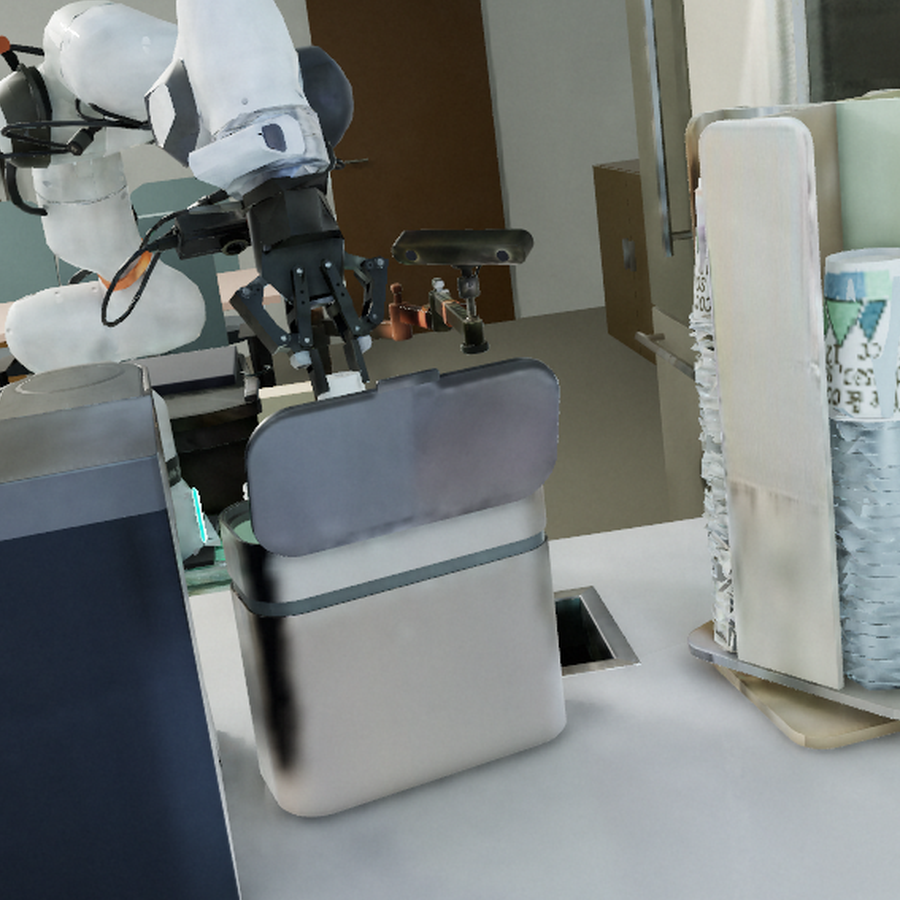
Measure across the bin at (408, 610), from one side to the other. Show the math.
Physical span ≈ 24.2 cm
Opposite edges: (235, 615), (550, 563)
Apparent span = √((550 − 235)² + (615 − 563)²) = 319 px
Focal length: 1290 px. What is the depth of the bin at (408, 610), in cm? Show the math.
Distance from the camera = focal length × physical span ÷ apparent span = 1290 × 24.2 ÷ 319 = 97.9 cm
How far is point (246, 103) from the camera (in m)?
1.023
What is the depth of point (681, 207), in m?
2.779
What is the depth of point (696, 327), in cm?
101.0
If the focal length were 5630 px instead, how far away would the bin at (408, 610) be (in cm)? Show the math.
Distance from the camera = focal length × physical span ÷ apparent span = 5630 × 24.2 ÷ 319 = 427.1 cm
